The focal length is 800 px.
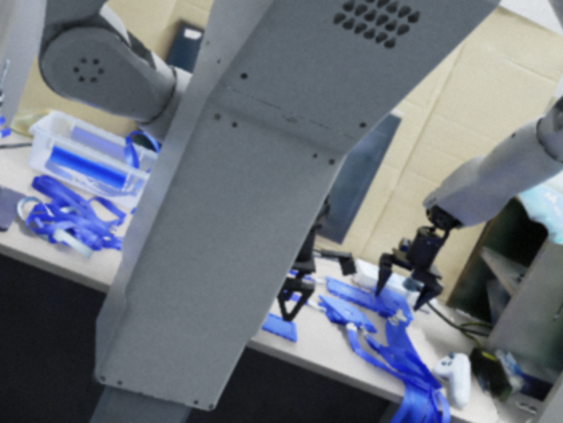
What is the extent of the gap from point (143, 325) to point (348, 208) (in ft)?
2.699

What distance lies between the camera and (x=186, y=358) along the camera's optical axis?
1026 millimetres

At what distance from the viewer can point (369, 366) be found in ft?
4.624

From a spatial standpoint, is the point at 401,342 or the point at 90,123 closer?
the point at 401,342

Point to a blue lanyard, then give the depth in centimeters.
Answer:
(59, 214), 136.7 centimeters

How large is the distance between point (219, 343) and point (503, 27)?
41.63 inches

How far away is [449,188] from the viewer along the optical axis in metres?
1.545

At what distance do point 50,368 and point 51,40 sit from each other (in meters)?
1.127

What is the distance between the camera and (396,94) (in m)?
0.861

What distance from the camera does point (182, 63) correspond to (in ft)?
5.484

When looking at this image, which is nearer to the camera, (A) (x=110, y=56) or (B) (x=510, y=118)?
(A) (x=110, y=56)

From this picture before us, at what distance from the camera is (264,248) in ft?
3.239

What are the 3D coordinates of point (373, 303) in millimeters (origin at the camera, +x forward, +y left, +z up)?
(1678, -193, -191)

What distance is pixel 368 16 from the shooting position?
781 mm

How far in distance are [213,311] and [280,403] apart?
1.029m

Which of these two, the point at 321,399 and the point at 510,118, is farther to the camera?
the point at 321,399

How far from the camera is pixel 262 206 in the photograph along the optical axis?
965 millimetres

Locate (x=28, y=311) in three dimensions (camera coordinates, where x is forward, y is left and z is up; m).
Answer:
(1.854, 0.585, -0.230)
